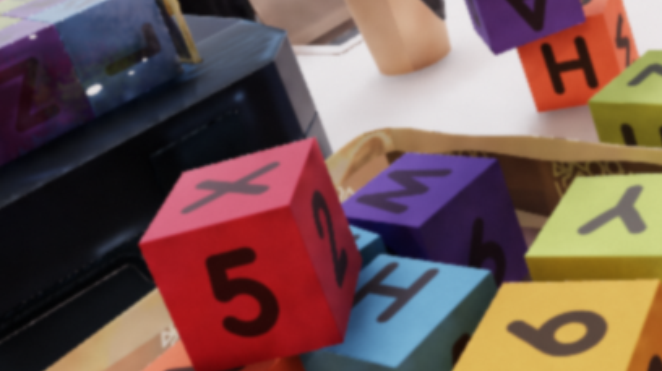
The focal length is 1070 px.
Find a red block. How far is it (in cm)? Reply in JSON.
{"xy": [283, 268], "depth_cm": 32.4}
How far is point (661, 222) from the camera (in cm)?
33.2
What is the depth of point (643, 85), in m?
0.44
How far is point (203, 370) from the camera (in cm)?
33.9
